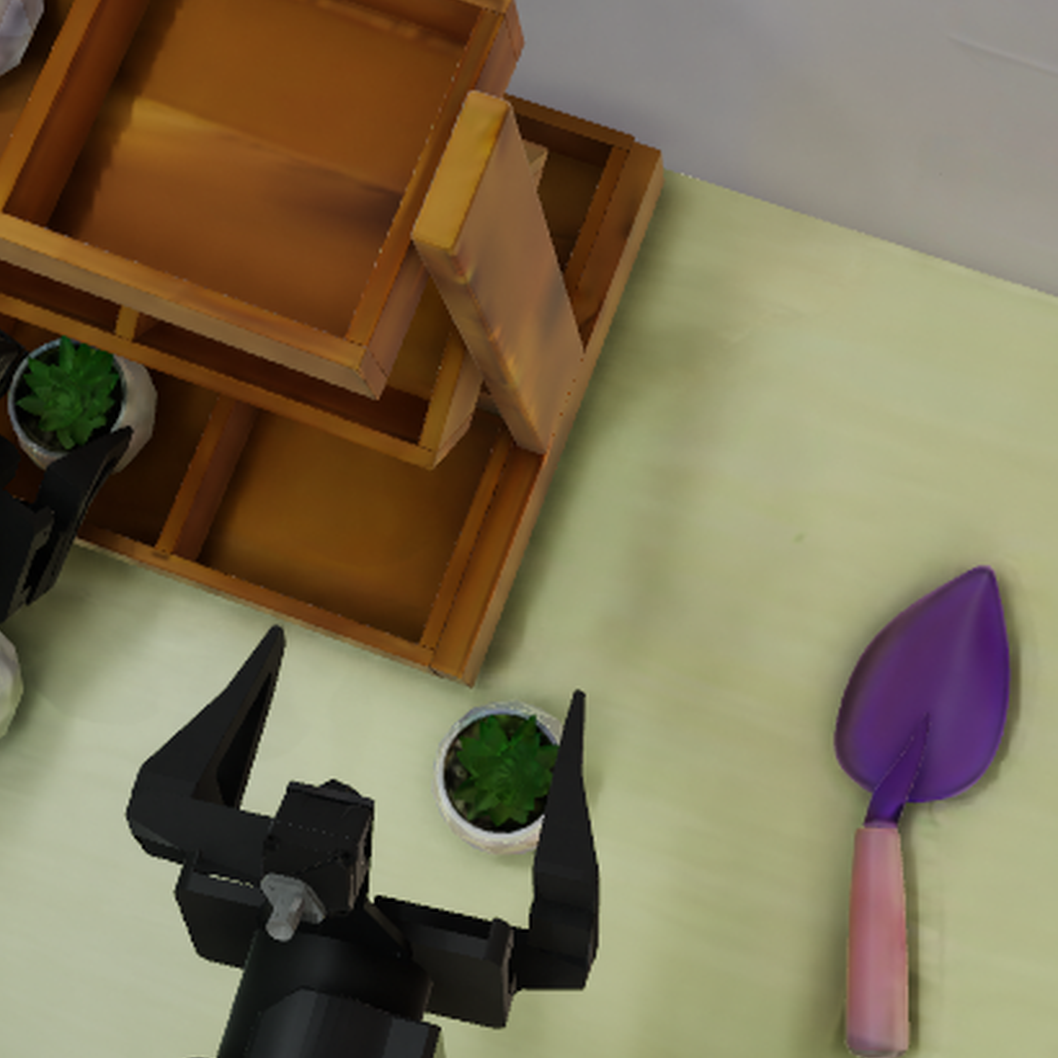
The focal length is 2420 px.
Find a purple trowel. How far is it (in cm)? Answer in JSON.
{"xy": [932, 744], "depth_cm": 106.9}
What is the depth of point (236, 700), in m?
0.772
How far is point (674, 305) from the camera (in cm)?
113.7
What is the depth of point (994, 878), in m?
1.054
